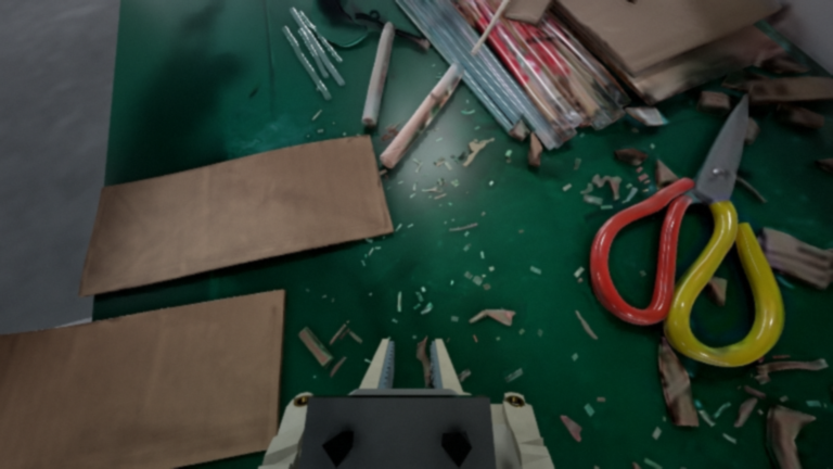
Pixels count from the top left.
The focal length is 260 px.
Question: To aim at the plain brown cardboard strip at (311, 201), where should the TCP go, across and up or down? [cm] Number only. Use signs: + is right and up.
Answer: -8.0, 9.7

Question: In which lateral direction, left or right, does pixel (278, 331) sit relative to the gripper?
Answer: left

Question: How far ahead, along the approach direction, is the cardboard sheet at (734, 49) from the gripper fingers? [cm] Number only.
Answer: 10.2

